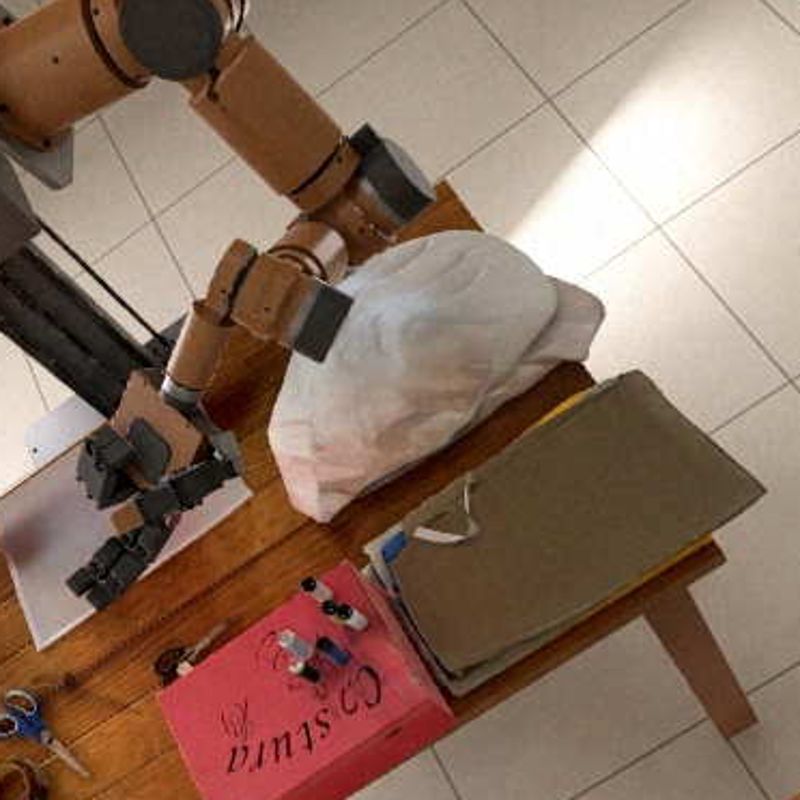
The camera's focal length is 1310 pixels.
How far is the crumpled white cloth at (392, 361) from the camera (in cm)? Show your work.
Physical span ≈ 42.5 cm
Edge pixels: (268, 439), (541, 269)
Apparent span = √((541 - 268)² + (439 - 269)²) = 322 px
Distance = focal length × physical span / apparent span = 1310 × 42.5 / 322 = 172.9 cm
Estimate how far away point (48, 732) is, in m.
1.828
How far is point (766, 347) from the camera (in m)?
2.410
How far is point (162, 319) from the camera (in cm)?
311.2
